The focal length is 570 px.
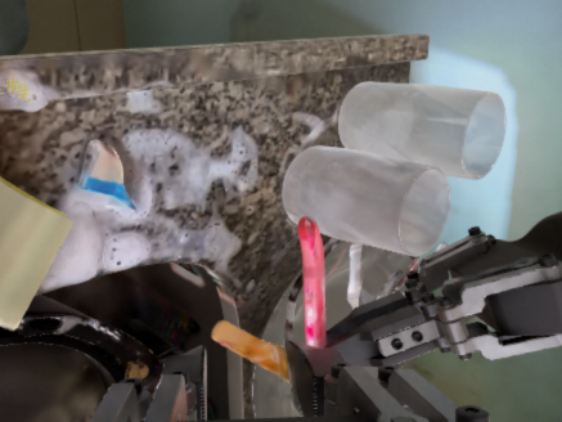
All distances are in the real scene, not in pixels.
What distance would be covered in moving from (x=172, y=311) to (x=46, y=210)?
0.834ft

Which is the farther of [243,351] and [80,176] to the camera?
[243,351]

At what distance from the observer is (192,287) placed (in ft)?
1.64

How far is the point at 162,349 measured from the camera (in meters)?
0.49

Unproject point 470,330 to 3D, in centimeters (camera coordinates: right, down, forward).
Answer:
(8.9, 5.6, 27.6)

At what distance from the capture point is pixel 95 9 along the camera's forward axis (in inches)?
47.90

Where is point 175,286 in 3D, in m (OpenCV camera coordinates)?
(-0.098, 0.070, 0.521)

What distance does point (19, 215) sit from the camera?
0.30 m

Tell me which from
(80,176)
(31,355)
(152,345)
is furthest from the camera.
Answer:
(152,345)

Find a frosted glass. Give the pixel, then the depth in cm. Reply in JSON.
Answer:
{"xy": [412, 212], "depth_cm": 45.7}

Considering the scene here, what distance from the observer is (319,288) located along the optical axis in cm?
28.1

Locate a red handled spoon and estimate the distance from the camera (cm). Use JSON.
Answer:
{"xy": [311, 266], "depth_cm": 27.9}

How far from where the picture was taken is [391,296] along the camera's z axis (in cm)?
30.7

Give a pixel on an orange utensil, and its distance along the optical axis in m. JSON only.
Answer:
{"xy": [268, 359], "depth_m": 0.450}

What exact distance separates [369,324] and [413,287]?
0.122 ft

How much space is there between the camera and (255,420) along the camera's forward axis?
0.14 meters

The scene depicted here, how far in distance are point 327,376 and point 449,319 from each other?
0.381 ft

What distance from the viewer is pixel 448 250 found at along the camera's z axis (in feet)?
1.05

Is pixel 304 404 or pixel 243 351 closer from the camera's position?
pixel 304 404

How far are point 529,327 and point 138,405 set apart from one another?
0.19 metres
